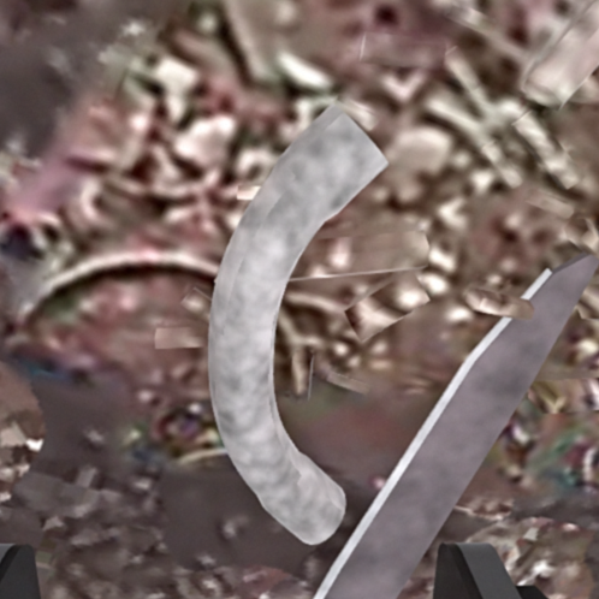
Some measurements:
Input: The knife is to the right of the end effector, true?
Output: Yes
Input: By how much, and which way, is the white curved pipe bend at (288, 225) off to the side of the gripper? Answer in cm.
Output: right by 1.1
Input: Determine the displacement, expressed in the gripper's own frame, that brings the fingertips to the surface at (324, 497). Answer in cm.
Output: right by 2.4, then down by 5.4, then forward by 8.4
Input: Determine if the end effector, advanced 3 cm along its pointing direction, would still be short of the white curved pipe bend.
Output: Yes
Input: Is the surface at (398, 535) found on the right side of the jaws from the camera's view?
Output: Yes
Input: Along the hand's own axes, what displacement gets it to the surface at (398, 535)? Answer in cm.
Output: right by 5.4, then down by 8.2, then forward by 9.7
